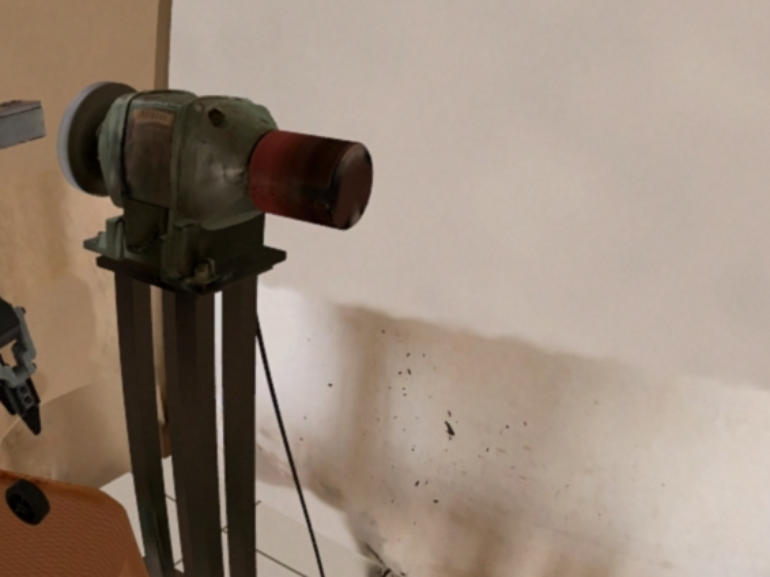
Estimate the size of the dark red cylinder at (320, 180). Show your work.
Physical size ≈ 11.4 cm
Opposite edges: (248, 169), (371, 189)
Size in pixels = sqrt((371 - 248)^2 + (189 - 169)^2) = 125 px
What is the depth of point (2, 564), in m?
0.392
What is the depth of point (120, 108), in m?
0.577
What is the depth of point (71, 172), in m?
0.626
